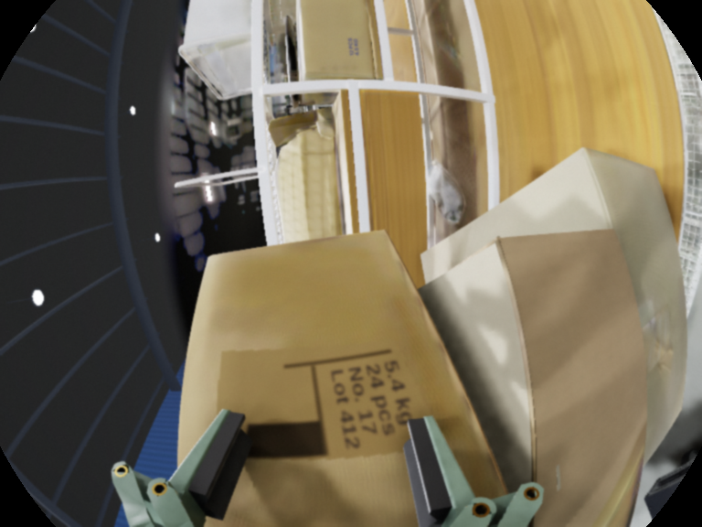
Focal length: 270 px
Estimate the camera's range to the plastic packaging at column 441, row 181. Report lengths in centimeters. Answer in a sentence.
In camera coordinates, the plastic packaging at column 441, row 181 has a depth of 97.6 cm.
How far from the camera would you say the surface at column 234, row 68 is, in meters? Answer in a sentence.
Relative to the camera, the surface at column 234, row 68 sits at a depth of 0.664 m.
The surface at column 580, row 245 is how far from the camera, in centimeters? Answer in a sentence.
The surface at column 580, row 245 appears at a camera distance of 15.7 cm.
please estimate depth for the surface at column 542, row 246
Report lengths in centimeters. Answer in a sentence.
The z-distance from the camera to the surface at column 542, row 246 is 14.9 cm.
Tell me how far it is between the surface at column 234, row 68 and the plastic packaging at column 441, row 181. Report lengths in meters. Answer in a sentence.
The distance separating the surface at column 234, row 68 and the plastic packaging at column 441, row 181 is roughly 0.845 m.
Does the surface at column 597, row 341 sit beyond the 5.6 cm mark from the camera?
Yes
